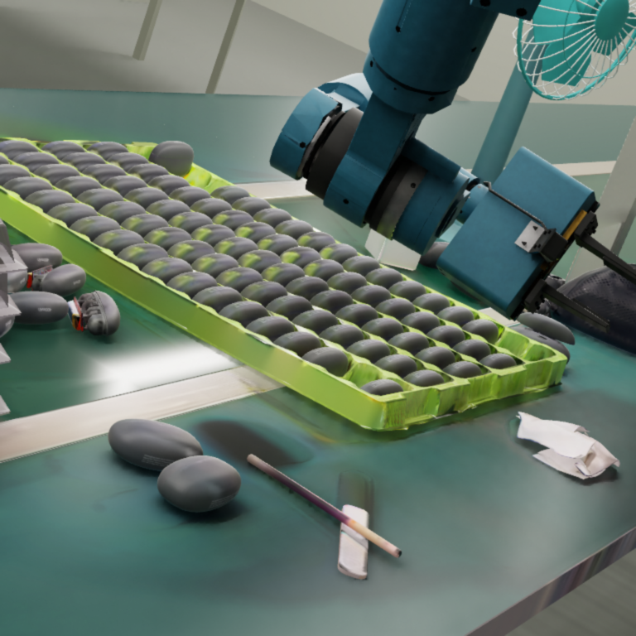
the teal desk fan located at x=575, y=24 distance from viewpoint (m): 1.97
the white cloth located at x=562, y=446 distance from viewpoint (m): 1.48
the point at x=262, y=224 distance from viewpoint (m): 1.75
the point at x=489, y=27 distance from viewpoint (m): 1.19
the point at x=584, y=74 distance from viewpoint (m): 2.03
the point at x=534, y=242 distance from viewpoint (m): 1.55
